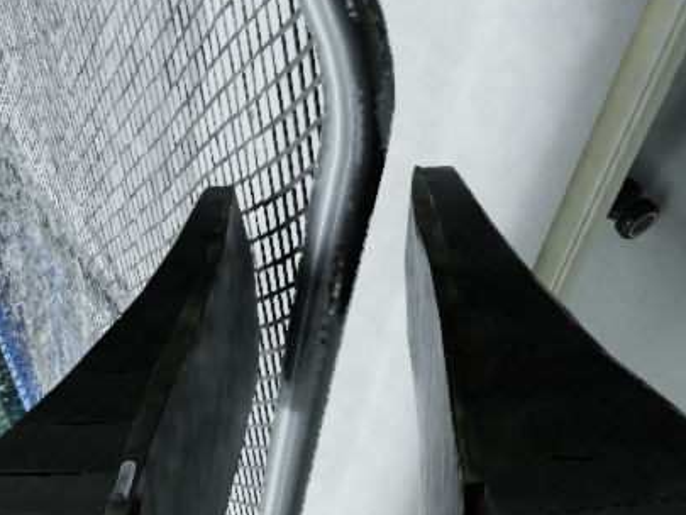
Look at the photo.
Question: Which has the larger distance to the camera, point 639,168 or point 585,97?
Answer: Comparing how far point 639,168 and point 585,97 are from the camera, the farther is point 639,168.

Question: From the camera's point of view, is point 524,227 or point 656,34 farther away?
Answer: For point 656,34 versus point 524,227, the deeper object is point 656,34.

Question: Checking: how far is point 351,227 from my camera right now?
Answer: From the lens, point 351,227 is about 99 mm away.

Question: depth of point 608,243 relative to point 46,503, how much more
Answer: The front-to-back separation from point 46,503 back to point 608,243 is 1356 mm.

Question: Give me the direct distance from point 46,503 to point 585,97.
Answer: A straight line from point 46,503 to point 585,97 would be 107 mm long.

